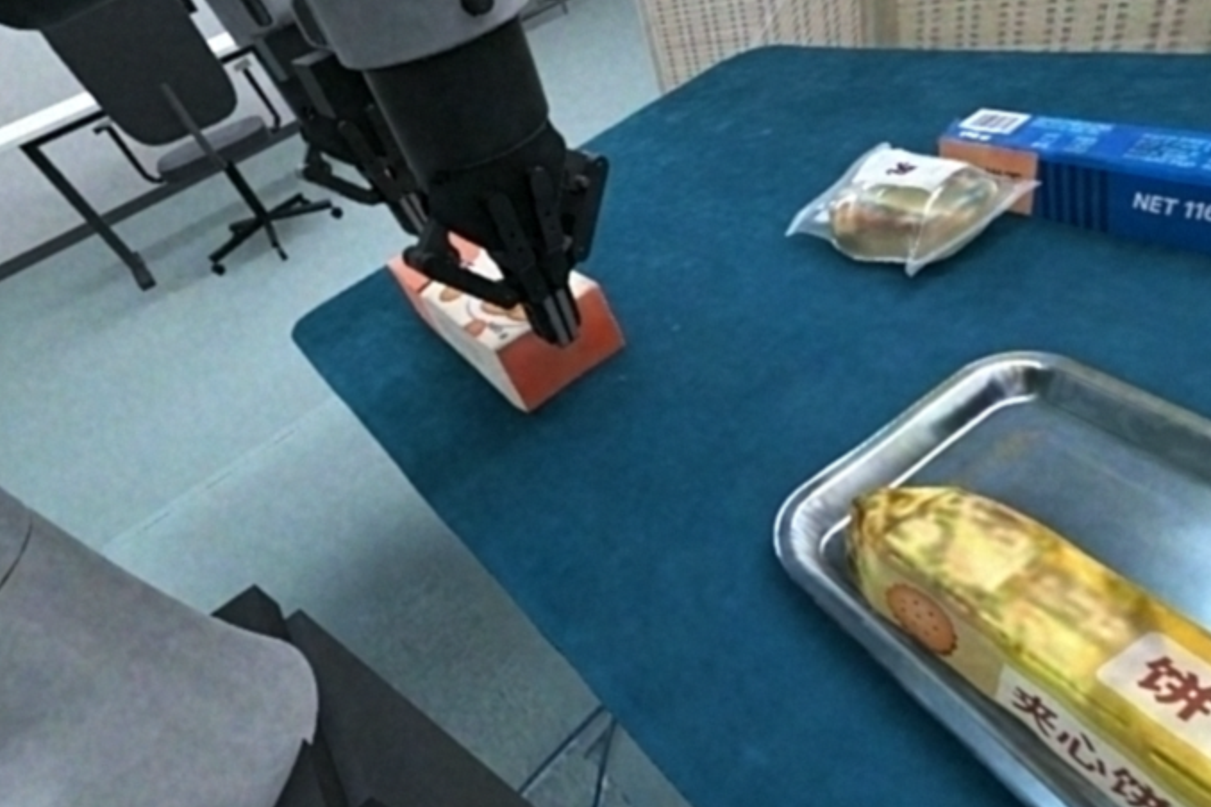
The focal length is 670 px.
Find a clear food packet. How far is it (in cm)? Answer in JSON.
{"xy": [935, 209], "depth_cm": 42.7}
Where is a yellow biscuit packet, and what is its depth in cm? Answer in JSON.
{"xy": [999, 607], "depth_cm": 23.0}
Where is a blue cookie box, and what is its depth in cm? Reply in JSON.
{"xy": [1190, 197], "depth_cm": 38.4}
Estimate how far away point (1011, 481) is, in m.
0.321
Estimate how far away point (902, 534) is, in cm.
26.0
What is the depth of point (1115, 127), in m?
0.436
